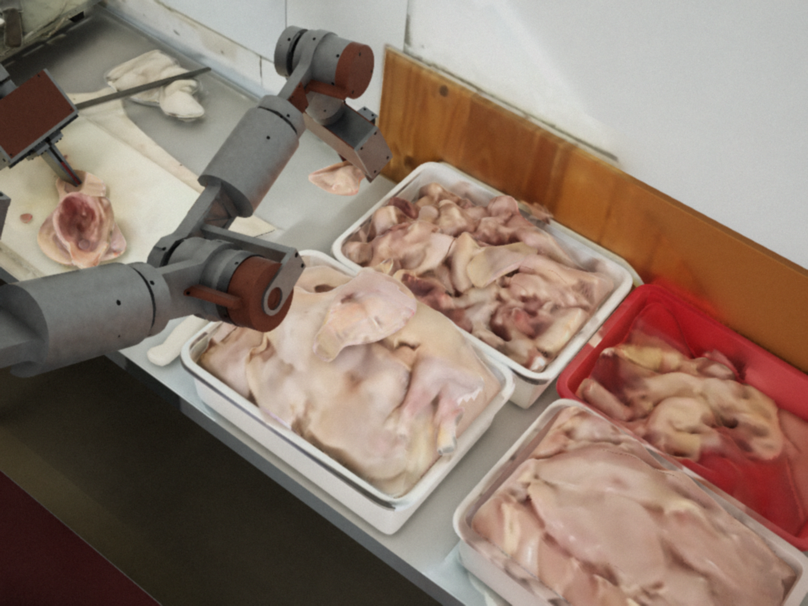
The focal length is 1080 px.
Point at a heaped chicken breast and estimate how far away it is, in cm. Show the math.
Location: (510, 533)
Endpoints: (494, 491), (595, 569)
Apparent span = √((595 − 494)² + (569 − 491)²) = 128 px
True span ≈ 14.6 cm
Depth = focal length × true span / apparent span = 1080 × 14.6 / 128 = 123.2 cm
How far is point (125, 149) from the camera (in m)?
1.776
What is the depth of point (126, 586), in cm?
189.8
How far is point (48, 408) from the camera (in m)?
2.500
